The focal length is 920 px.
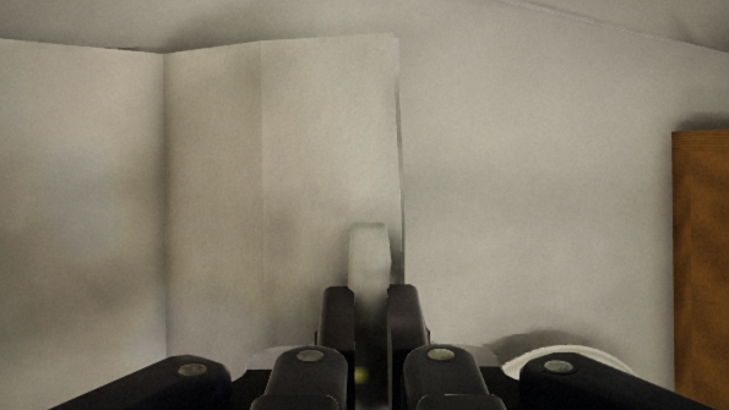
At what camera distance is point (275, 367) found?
0.476 feet

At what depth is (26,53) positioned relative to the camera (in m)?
0.207

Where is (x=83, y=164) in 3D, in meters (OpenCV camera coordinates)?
(-0.066, -0.009, 0.214)

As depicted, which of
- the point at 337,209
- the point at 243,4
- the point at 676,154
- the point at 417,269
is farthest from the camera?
the point at 676,154

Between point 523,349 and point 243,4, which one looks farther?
point 523,349

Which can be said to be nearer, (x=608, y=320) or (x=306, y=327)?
(x=306, y=327)

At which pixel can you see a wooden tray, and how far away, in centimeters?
(710,357), 35.1 centimeters

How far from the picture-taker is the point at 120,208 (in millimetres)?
218

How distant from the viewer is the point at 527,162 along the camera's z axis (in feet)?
1.019

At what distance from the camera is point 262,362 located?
0.522ft

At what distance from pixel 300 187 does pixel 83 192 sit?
0.052 m

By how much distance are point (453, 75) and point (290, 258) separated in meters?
0.110

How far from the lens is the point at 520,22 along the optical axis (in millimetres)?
307

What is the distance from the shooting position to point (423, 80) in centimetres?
28.1

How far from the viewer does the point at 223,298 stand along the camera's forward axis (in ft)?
0.702

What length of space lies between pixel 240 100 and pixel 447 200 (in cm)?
9.8

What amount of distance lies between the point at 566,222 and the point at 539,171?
0.074 feet

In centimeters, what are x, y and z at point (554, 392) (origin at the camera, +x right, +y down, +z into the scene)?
(2.8, 2.8, 13.7)
